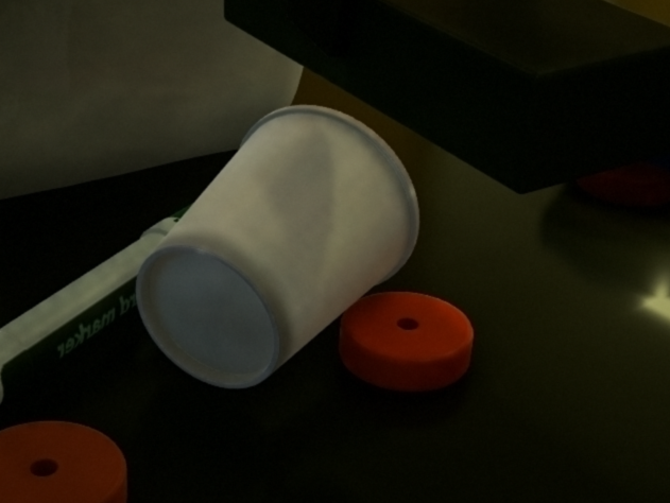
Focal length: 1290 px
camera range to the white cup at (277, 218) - 325 mm
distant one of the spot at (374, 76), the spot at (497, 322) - The spot at (497, 322)
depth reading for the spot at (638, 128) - 265 mm
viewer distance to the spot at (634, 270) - 411 mm
